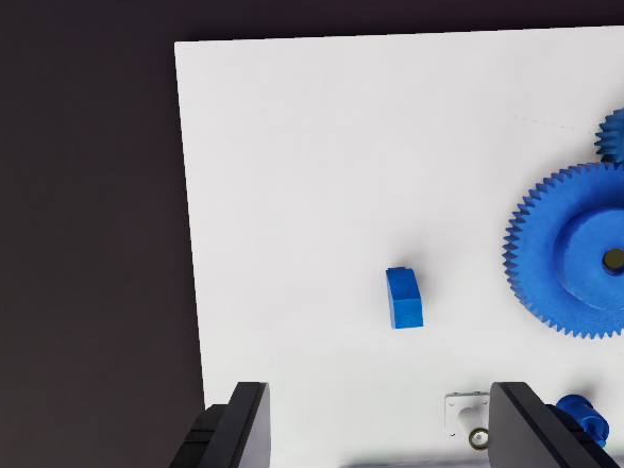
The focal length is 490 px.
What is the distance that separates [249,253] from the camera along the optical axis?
0.592 ft

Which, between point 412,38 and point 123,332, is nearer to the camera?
point 412,38

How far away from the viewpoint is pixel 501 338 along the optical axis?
0.595 feet

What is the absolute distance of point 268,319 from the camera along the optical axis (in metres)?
0.184

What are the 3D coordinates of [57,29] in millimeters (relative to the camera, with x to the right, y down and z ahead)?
(-89, -72, 178)

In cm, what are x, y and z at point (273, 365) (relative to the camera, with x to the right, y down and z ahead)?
(-1.4, 5.0, 18.7)

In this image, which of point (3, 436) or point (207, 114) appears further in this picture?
point (3, 436)

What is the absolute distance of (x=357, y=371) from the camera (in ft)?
0.610

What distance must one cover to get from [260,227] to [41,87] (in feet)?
0.303

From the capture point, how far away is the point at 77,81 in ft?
0.591

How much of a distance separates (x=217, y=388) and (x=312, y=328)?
1.71 inches

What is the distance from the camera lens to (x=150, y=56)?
0.178 m

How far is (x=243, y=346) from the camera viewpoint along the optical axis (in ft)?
0.611

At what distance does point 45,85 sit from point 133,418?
13.0cm

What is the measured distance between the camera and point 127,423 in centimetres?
20.1

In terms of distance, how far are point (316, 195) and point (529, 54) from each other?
0.087 m

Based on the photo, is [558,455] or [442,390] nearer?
[558,455]
